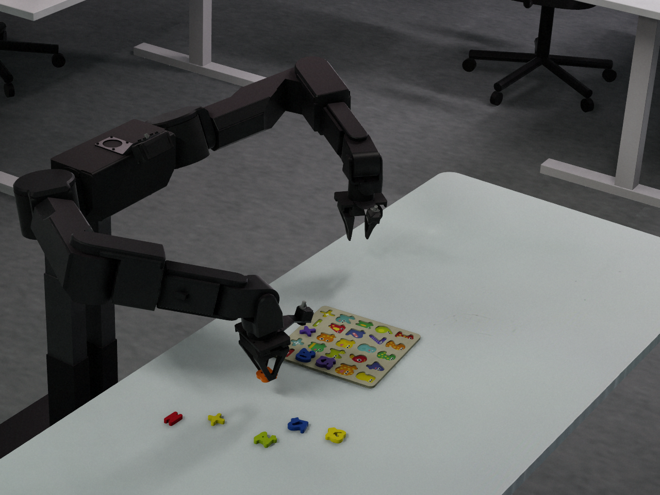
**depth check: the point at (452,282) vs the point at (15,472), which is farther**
point at (452,282)

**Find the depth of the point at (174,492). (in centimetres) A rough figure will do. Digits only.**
270

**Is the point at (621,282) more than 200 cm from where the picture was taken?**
Yes

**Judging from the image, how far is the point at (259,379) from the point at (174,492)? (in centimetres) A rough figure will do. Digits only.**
39

